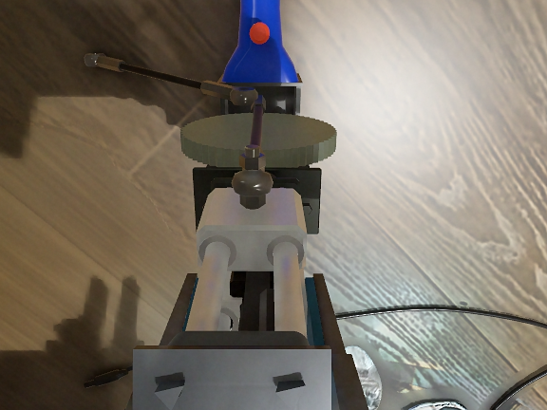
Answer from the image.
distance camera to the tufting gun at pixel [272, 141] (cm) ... 24.3
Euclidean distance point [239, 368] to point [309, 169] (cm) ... 17.0
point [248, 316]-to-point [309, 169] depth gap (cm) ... 8.9
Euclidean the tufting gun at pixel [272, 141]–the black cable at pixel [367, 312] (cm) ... 23.2
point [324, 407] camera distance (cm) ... 6.5
